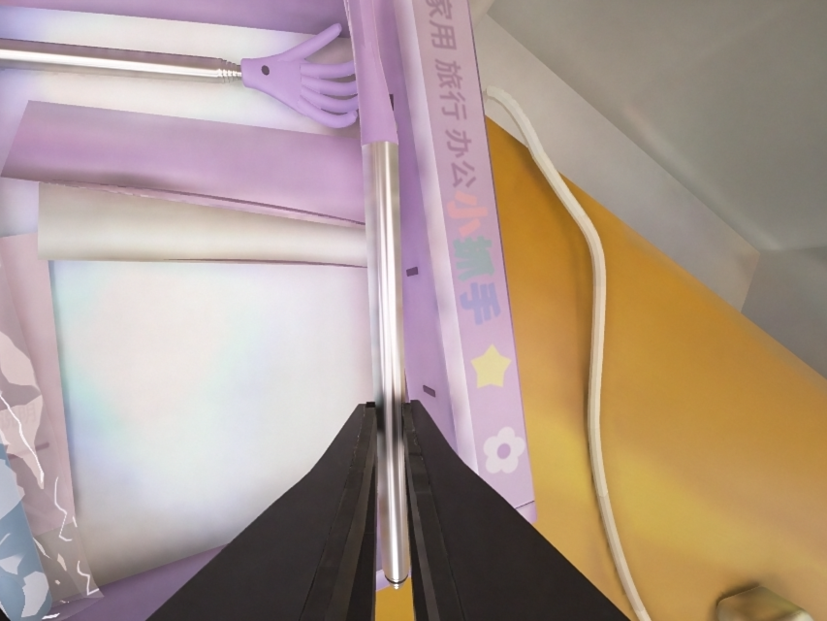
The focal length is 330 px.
How far is the white cable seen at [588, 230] from my fingertips (cm)?
19.8
What planar move lines the claw up with the lilac scratcher seen at [280, 75], no forward motion (cm)? Use signs: + is right and up.
[-5.5, +10.4]
Robot, how far forward along the approach axis is the lilac scratcher seen at [280, 75] from your fingertips (cm)?
12.1
